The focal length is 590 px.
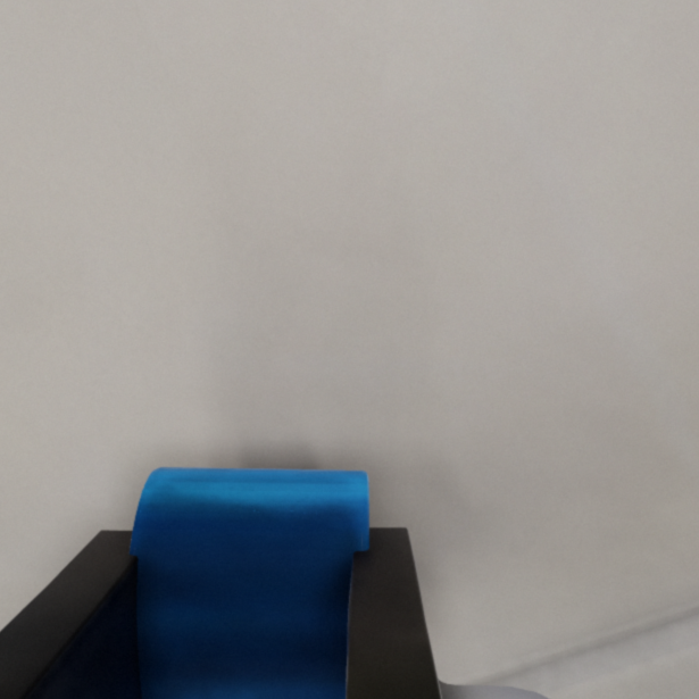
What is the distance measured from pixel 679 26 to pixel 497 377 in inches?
2.32

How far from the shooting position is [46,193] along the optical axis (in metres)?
0.09

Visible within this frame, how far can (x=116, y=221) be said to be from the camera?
0.09 meters

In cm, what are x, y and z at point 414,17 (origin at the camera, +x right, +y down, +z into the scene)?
(1.0, -5.0, 8.9)

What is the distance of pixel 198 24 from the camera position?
0.09 m

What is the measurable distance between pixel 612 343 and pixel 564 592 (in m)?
0.04

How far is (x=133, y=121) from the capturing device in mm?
91

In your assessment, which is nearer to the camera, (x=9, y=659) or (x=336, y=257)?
(x=9, y=659)

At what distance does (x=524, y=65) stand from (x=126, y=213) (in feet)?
0.21

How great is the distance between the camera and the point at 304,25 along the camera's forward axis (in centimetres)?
8.9

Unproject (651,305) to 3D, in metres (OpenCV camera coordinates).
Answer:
(0.048, -0.007, 0.094)

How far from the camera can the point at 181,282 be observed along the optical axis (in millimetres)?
94

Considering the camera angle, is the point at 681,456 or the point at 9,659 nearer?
the point at 9,659

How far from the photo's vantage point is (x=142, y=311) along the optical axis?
0.310 ft

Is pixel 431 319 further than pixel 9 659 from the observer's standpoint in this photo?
Yes

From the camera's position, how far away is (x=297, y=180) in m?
0.09

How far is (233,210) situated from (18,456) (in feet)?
0.18

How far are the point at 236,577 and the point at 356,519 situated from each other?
0.02 metres

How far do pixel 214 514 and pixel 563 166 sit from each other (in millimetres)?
72

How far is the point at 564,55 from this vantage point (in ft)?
0.29

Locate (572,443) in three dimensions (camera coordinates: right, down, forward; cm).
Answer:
(3.6, 1.5, 9.7)
